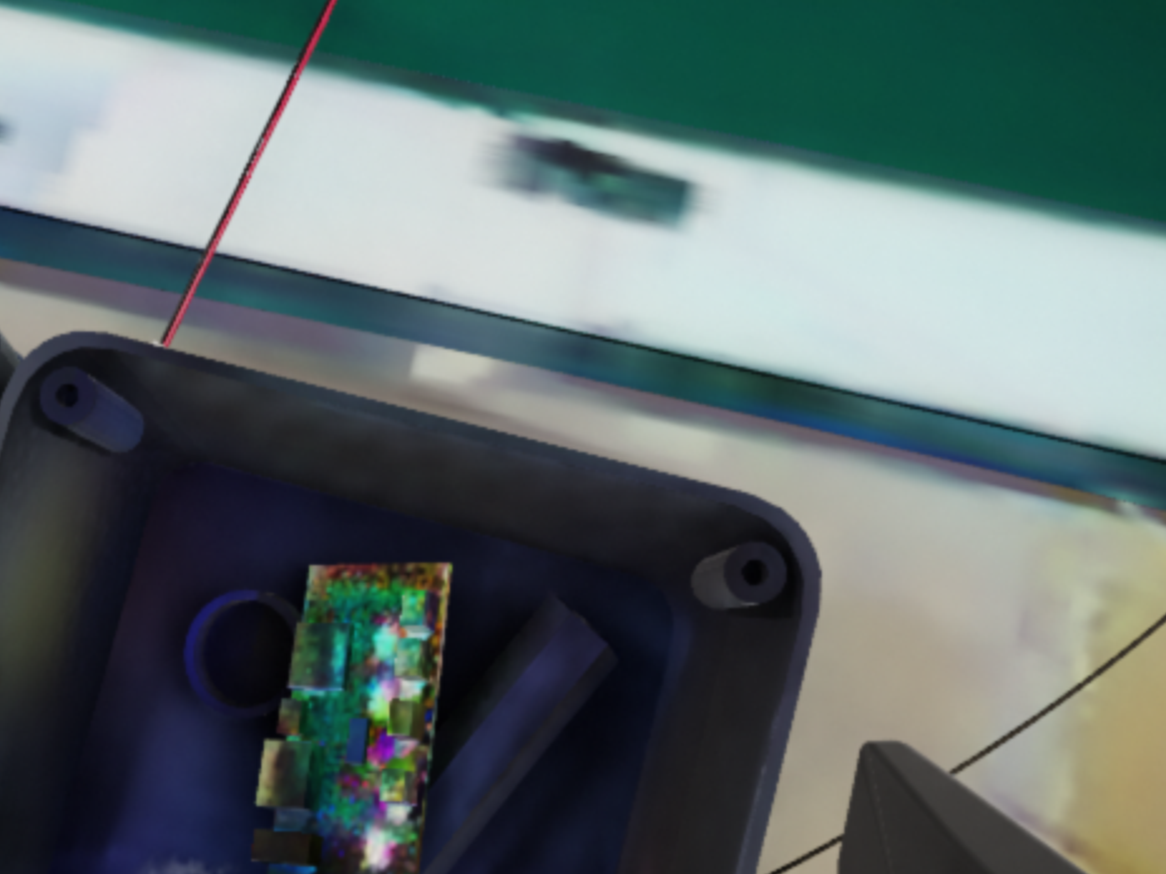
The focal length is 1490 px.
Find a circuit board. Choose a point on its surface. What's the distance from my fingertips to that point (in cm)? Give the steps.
Where the fingertips would meet: at (388, 808), depth ≈ 11.0 cm
Circuit board: at (380, 681), depth ≈ 30.1 cm
Forward = object depth - fingertip depth = 30.1 - 11.0 = 19.1 cm
Right of the fingertips ≈ -0.3 cm
Down from the fingertips ≈ 2.4 cm
Total distance = sqrt(forward^2 + right^2 + down^2) = sqrt(19.1^2 + (-0.3)^2 + 2.4^2) = 19.3 cm
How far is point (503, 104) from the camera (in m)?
0.342
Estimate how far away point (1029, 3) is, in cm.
33.7
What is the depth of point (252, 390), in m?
0.257
